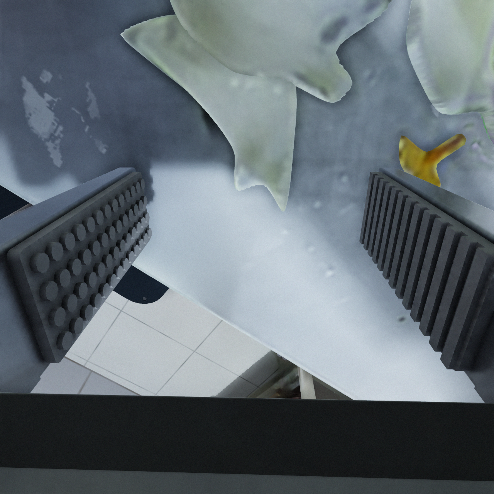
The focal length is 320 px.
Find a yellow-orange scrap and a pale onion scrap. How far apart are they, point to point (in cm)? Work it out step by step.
Yellow-orange scrap: pixel (421, 159), depth ≈ 10.9 cm
Pale onion scrap: pixel (225, 66), depth ≈ 9.3 cm
Offset in the image plane ≈ 6.9 cm
Depth offset = 10.9 - 9.3 = 1.6 cm
Total distance = √(offset in the image plane² + depth offset²) = √(6.9² + 1.6²) = 7.1 cm
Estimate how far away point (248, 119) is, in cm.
9.8
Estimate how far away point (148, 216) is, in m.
0.10
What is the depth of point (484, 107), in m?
0.10
